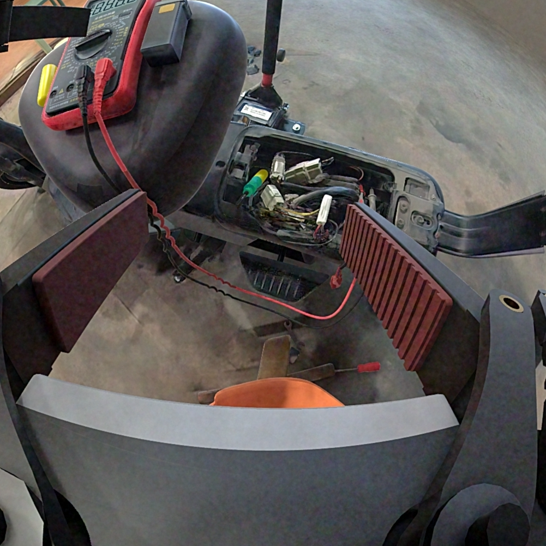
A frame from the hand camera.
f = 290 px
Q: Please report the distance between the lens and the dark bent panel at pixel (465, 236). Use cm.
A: 34 centimetres.
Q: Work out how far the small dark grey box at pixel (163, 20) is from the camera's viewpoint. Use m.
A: 0.16 metres.
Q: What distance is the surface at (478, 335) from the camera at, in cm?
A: 4 centimetres.
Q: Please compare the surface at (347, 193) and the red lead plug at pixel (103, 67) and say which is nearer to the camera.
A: The red lead plug at pixel (103, 67).
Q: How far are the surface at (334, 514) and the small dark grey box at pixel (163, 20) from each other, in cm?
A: 28 centimetres.
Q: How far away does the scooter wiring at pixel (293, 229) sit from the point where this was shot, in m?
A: 0.38 metres.
